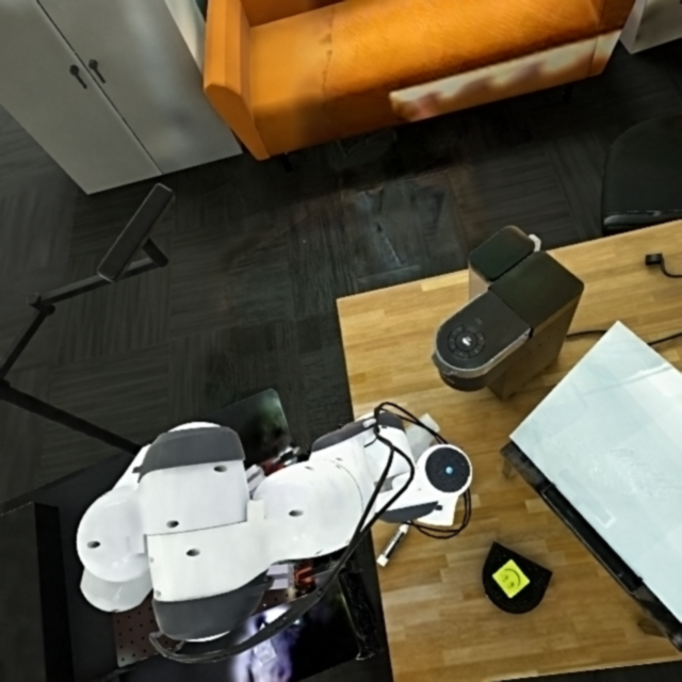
Input: The water tank lid near (514, 250): less than 200 centimetres from camera? Return JSON.
Output: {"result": true}
Input: What distance is the black coffee machine near (502, 325) from the camera at, in centimeters? Return JSON.
Output: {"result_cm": 97.0}
Input: Find the depth of the drip tray grate near (529, 605). Give it in centimeters. Return JSON.
Output: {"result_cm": 101.4}
Input: please estimate depth for the spot at (573, 353)
Give it in centimeters. Return JSON.
Output: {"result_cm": 123.5}
Input: Say the depth of the yellow sponge near (506, 573). Give it in centimeters. Return JSON.
Output: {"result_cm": 102.6}
Input: Compute the norm of the vector from the drip tray grate near (529, 605) to the black board stand near (647, 599). Give it in centimeters. Return JSON.
Output: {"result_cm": 23.5}
Input: I want to know how far the spot at (215, 504) is from the yellow sponge near (506, 573). Give it in centimeters. Return JSON.
Output: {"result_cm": 72.6}
Input: Determine whether the black board stand near (647, 599) is located at a distance greater than 140 centimetres from the camera. Return JSON.
Output: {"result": false}
